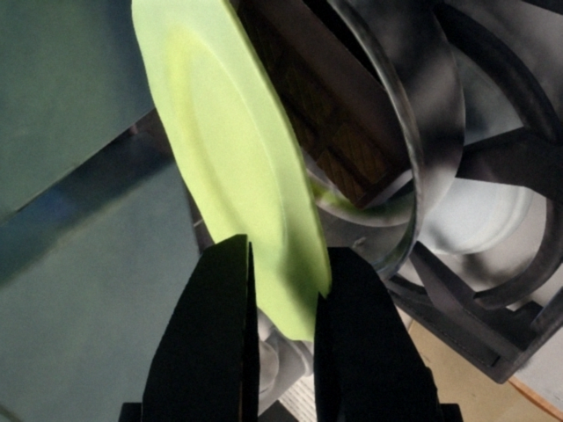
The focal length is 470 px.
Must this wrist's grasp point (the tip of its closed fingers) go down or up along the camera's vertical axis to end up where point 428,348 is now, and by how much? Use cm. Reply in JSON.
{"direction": "down", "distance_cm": 11.0}

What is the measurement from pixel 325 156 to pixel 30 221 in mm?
122

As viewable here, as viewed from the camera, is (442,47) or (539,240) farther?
(539,240)

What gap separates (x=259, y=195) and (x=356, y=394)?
5.8 cm

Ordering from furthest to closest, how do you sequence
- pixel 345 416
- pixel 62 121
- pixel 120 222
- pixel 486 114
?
pixel 120 222, pixel 62 121, pixel 486 114, pixel 345 416

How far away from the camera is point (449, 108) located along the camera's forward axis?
9.8 cm

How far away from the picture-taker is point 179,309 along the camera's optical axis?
0.082 meters

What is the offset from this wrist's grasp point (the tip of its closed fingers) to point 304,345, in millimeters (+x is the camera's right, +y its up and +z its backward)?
(17, -90, -252)

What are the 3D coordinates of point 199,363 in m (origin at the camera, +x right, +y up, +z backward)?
(-0.013, -0.024, -0.075)

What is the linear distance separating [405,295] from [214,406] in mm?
122

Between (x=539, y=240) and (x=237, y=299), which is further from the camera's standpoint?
(x=539, y=240)

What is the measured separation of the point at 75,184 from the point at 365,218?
0.403 ft

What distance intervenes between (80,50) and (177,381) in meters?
0.116

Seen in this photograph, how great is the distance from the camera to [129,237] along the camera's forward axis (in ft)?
0.676

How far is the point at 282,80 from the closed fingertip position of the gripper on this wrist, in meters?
0.054

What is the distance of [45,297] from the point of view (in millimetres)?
178

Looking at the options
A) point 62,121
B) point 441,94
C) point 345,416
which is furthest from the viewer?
point 62,121

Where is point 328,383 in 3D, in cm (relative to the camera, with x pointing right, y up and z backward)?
(0.8, -2.9, -7.7)

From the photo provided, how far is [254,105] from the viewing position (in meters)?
0.083

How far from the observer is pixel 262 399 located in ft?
1.125

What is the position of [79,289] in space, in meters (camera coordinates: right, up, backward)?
(-0.084, -0.033, -0.193)

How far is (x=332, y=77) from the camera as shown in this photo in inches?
4.62

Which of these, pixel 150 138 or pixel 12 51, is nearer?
pixel 12 51

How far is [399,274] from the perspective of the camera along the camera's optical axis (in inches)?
7.76

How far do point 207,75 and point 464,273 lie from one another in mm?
115

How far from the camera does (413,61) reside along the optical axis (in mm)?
90

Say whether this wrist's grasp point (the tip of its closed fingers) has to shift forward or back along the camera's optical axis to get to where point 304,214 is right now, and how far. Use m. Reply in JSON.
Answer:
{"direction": "back", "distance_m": 0.025}
